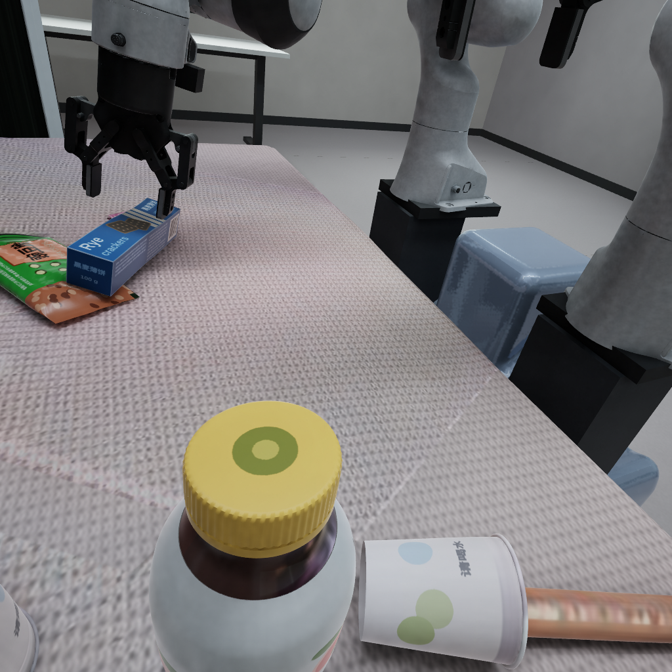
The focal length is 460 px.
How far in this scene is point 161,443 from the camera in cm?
38.3

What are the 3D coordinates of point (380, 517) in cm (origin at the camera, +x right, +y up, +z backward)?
(3.4, -13.9, -35.4)

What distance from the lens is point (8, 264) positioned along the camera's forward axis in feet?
1.728

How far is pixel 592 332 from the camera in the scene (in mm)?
583

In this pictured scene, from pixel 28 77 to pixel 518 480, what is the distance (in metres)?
1.348

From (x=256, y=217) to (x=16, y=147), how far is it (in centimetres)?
54.4

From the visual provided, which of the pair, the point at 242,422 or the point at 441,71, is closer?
the point at 242,422

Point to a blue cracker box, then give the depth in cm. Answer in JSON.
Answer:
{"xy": [142, 232], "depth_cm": 57.2}

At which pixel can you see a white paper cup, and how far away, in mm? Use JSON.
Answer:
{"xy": [444, 596], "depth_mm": 255}

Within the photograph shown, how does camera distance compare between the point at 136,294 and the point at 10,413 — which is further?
the point at 136,294

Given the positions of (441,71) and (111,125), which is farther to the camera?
(441,71)

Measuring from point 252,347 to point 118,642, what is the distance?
0.956ft

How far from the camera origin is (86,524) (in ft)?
1.046

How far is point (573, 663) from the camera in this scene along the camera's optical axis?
0.948 ft

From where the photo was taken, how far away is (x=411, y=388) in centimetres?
48.4

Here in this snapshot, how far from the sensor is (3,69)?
1030mm

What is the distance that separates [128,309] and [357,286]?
0.295m

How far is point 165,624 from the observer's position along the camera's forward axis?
12.7 centimetres

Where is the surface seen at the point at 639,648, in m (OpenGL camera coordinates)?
(0.198, -0.203, -0.302)
